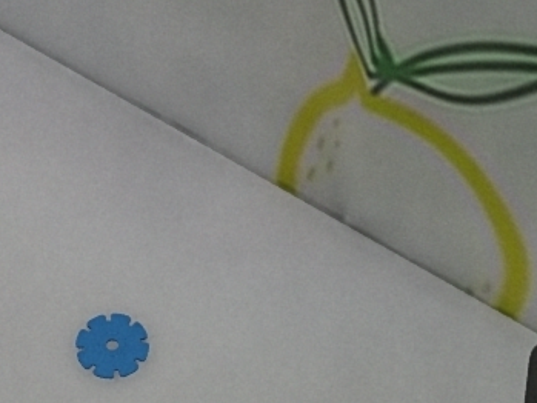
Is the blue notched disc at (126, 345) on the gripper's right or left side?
left
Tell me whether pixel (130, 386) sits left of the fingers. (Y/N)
Y
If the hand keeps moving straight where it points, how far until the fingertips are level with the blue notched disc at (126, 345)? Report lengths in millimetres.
295 mm
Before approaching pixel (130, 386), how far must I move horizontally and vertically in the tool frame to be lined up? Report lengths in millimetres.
left: 11 mm, down: 118 mm
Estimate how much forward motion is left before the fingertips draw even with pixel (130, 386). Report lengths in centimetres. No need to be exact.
28 cm
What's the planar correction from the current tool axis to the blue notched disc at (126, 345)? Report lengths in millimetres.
left: 13 mm, down: 104 mm
